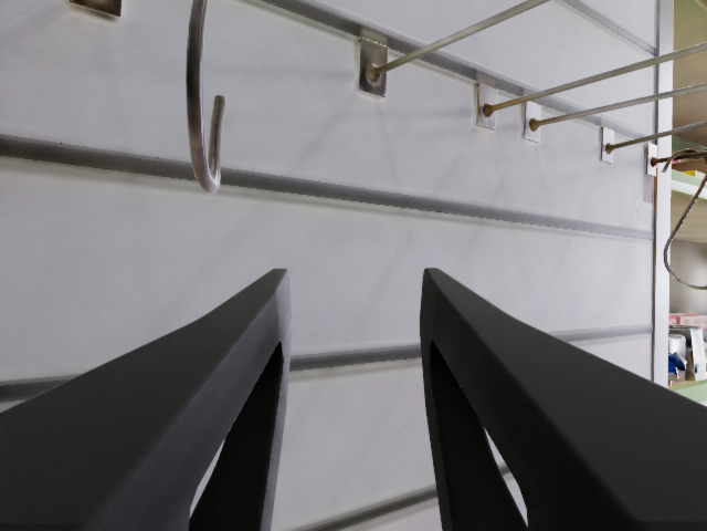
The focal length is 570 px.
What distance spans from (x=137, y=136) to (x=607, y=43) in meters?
0.483

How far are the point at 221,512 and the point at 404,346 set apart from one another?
11.99 inches

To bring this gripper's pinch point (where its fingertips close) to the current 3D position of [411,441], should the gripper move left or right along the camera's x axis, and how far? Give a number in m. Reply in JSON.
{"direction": "right", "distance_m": 0.039}

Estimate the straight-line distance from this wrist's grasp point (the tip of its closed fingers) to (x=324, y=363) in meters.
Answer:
0.237

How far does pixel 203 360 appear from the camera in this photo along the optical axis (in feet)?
0.193

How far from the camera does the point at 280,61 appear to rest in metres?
0.322

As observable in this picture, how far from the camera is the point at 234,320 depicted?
2.86 inches

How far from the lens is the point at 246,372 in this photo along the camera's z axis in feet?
0.233

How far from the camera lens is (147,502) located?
0.136 feet

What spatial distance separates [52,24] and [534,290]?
1.273 ft

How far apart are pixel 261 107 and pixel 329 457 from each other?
208mm

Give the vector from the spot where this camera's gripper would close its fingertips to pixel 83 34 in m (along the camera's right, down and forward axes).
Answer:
(-0.122, -0.110, 0.146)

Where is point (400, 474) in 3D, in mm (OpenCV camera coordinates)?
(32, 140, 381)

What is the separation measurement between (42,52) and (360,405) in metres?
0.254

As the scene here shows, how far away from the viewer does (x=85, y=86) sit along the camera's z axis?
25.7cm

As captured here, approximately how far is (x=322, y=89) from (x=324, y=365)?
0.165 metres

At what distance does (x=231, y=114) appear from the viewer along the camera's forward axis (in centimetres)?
30.2

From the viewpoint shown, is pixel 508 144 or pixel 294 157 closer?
pixel 294 157

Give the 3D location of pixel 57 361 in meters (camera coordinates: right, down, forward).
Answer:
(-0.130, 0.042, 0.249)

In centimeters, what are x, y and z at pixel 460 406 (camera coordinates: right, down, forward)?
(1.8, 2.3, 9.3)

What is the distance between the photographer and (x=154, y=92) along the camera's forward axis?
0.276m

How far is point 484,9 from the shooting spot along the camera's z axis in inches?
17.26

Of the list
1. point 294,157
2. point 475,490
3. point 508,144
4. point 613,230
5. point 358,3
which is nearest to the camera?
point 475,490

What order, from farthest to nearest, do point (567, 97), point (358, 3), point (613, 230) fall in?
point (613, 230) → point (567, 97) → point (358, 3)

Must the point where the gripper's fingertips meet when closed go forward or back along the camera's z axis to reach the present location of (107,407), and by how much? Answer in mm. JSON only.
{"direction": "back", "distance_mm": 62}

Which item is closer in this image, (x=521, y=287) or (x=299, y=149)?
(x=299, y=149)

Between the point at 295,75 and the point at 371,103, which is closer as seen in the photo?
the point at 295,75
